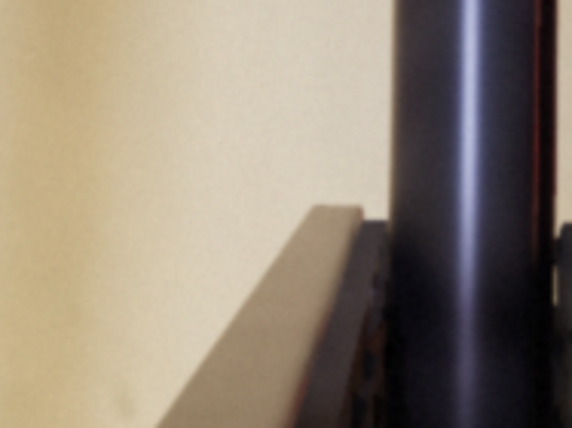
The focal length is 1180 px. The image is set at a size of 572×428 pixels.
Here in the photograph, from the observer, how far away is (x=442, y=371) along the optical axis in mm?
79

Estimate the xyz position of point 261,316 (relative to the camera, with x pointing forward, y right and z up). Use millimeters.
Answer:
(66, -1, -6)

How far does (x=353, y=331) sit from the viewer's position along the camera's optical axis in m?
0.07

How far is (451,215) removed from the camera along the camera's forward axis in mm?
80

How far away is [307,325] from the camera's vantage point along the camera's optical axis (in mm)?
64

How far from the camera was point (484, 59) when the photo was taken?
8.1 cm

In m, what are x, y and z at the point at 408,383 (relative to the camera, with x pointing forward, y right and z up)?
(0.081, 0.008, -0.012)

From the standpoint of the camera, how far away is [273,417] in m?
0.05

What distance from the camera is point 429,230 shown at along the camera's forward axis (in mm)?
81

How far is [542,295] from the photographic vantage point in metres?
0.08

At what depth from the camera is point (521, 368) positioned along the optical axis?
7.9 cm

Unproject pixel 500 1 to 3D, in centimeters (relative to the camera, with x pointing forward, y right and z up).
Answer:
(8.1, 1.5, 1.5)
